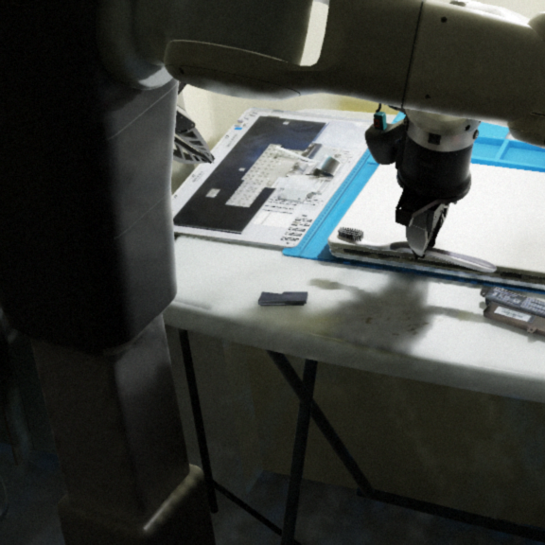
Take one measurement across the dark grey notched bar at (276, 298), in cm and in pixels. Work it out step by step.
Physical size ≈ 5.6 cm
Edges: (258, 298), (307, 298)
Size in the image = 307 - 258 = 49 px
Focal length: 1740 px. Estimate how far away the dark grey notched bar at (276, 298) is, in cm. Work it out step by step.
Distance = focal length * physical size / size in the image = 1740 * 5.6 / 49 = 198.9 cm
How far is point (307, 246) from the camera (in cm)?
205.5
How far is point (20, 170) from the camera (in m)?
1.520
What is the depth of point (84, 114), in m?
1.465
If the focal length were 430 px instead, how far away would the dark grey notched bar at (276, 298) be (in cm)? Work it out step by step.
Distance = focal length * physical size / size in the image = 430 * 5.6 / 49 = 49.1 cm
